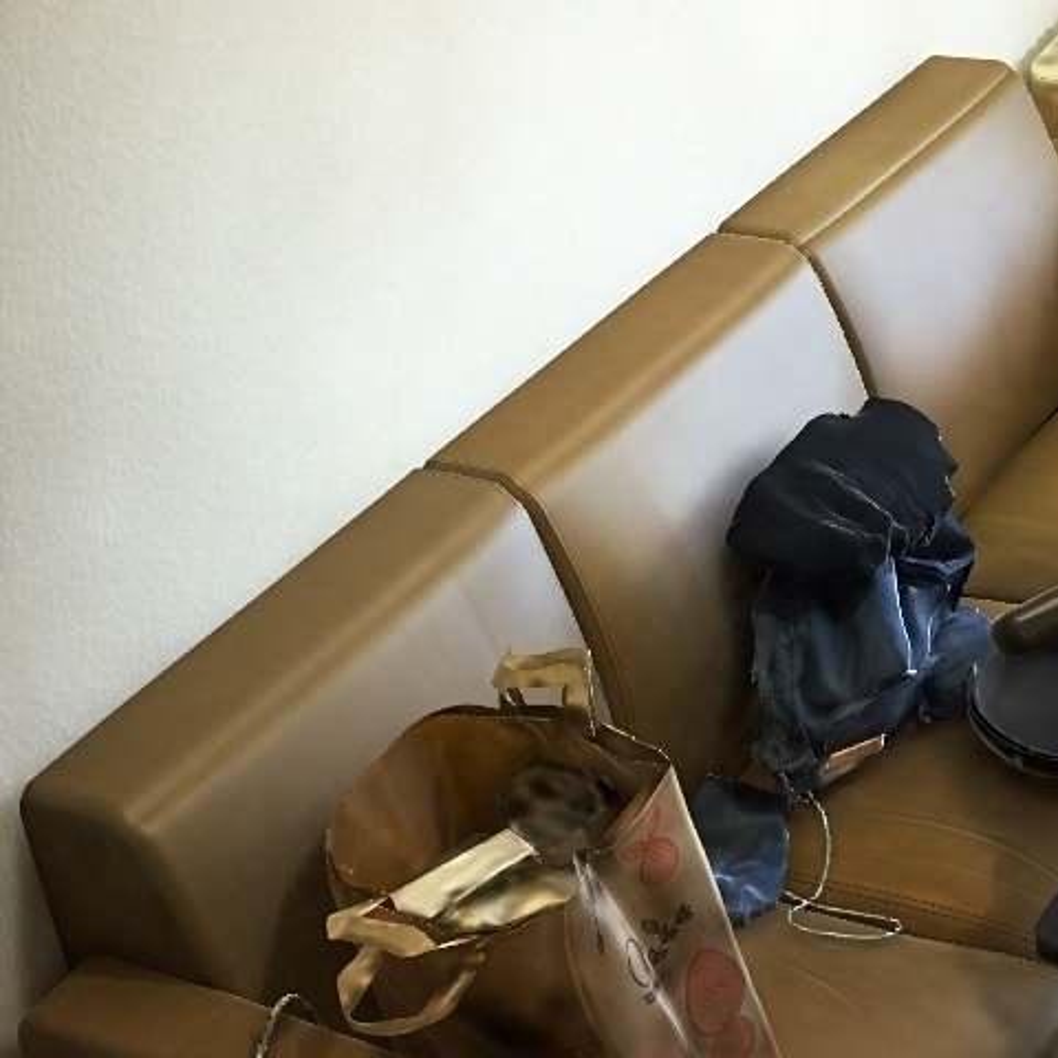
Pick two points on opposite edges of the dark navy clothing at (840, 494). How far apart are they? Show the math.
Actual size ≈ 17.6 cm
Edge pixels: (789, 443), (901, 555)
Size in the image = √((901 - 789)² + (555 - 443)²) = 158 px
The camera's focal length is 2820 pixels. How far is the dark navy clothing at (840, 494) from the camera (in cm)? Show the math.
Distance = focal length × actual size / size in the image = 2820 × 17.6 / 158 = 314.1 cm
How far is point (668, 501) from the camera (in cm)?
293.1
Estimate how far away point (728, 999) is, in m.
2.492
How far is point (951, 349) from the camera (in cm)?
339.6
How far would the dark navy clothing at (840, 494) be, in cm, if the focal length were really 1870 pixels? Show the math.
Distance = focal length × actual size / size in the image = 1870 × 17.6 / 158 = 208.3 cm
